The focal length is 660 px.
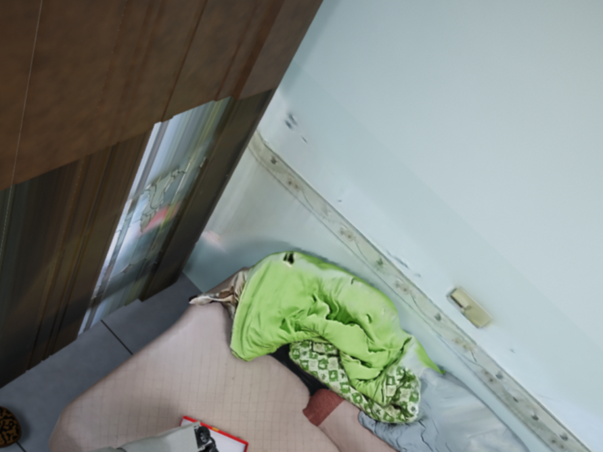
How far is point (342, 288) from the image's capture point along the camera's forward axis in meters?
2.59

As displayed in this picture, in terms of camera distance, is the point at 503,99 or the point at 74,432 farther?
the point at 74,432

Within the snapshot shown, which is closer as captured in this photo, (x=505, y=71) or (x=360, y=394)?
(x=505, y=71)

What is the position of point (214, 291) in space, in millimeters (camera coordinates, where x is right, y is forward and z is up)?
(-377, 2890, -287)

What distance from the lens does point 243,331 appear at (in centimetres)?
268.0

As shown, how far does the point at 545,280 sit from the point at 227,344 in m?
1.27

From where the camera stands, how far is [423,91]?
2198 millimetres

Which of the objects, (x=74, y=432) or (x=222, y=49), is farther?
(x=74, y=432)

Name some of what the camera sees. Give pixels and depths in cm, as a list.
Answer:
- black cloth [280, 352]: 273.9 cm
- beige blanket [231, 294]: 275.0 cm
- green quilt [375, 350]: 256.4 cm
- gray blue quilted blanket [450, 438]: 241.3 cm

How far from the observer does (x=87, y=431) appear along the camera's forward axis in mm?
2287

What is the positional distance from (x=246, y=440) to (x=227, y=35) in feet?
4.91

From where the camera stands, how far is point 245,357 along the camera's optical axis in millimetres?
2679

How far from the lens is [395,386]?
8.262 feet

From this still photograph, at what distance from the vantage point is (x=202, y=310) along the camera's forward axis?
110.00 inches

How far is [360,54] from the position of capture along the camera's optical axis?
228.0cm

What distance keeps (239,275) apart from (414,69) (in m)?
1.12

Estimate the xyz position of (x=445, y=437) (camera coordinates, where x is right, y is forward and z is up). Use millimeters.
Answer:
(527, 2421, -773)

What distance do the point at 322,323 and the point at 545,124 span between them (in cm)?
110.9
